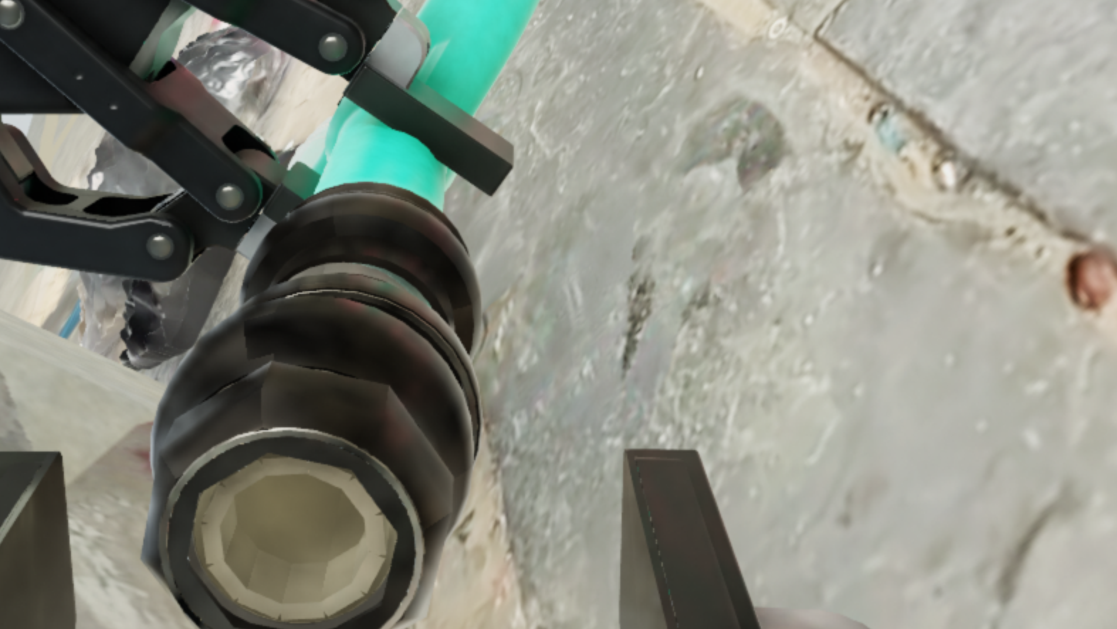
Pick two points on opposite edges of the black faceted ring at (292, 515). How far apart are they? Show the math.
Real span ~ 3.2 cm
Edges: (153, 486), (442, 546)
Span in pixels = sqrt((442 - 153)**2 + (546 - 486)**2) = 295 px
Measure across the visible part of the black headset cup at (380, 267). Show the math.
Real span ~ 3.5 cm
Edges: (262, 239), (481, 291)
Span in pixels = sqrt((481 - 262)**2 + (291 - 239)**2) = 225 px
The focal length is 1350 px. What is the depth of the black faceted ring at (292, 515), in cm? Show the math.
Distance = focal length * real span / span in pixels = 1350 * 3.2 / 295 = 14.6 cm
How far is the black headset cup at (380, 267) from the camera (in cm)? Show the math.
Distance = focal length * real span / span in pixels = 1350 * 3.5 / 225 = 21.0 cm
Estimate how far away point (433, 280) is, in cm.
20.3
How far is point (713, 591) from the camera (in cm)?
11.7
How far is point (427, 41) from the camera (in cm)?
28.5
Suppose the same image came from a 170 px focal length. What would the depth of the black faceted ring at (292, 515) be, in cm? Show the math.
Distance = focal length * real span / span in pixels = 170 * 3.2 / 295 = 1.8 cm
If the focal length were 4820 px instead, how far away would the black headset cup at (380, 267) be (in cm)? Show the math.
Distance = focal length * real span / span in pixels = 4820 * 3.5 / 225 = 75.0 cm
